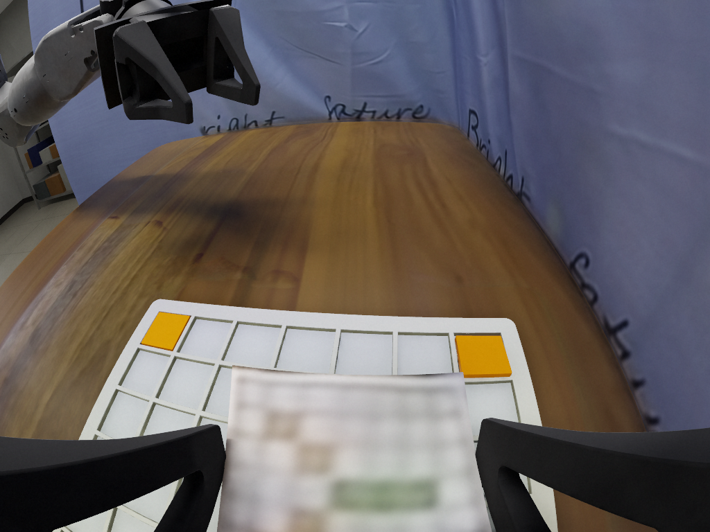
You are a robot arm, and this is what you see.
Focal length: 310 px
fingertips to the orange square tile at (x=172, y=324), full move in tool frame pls About 10.8cm left, 0.9cm up and 9.2cm forward.
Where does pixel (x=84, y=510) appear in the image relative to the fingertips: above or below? In the image, pixel (x=84, y=510) is below the fingertips.
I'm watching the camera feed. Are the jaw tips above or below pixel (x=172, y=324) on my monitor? The jaw tips appear below pixel (x=172, y=324) in the photo.
